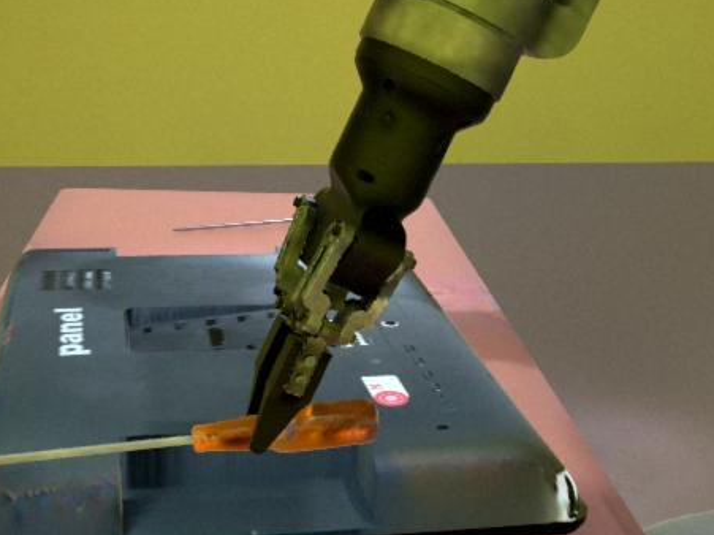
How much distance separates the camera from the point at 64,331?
2.604ft

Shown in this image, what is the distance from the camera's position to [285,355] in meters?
0.54

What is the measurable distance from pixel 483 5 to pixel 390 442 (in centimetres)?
26.3

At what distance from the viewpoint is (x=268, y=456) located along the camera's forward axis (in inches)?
26.31

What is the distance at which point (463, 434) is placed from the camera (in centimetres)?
67.0

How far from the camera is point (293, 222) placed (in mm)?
581

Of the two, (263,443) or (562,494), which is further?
(562,494)

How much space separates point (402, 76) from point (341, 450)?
9.94 inches

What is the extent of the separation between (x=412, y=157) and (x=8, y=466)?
27.0 cm

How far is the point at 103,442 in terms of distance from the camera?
64.1 cm

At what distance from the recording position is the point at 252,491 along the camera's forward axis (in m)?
0.66

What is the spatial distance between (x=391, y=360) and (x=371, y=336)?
0.04 m

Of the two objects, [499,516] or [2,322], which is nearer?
[499,516]

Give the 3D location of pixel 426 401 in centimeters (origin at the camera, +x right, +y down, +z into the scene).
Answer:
(4.3, 8.3, 71.4)

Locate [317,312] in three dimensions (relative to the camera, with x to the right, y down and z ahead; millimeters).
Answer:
(-18, 20, 524)

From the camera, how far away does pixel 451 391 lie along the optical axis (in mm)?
729

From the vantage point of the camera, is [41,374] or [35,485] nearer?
[35,485]
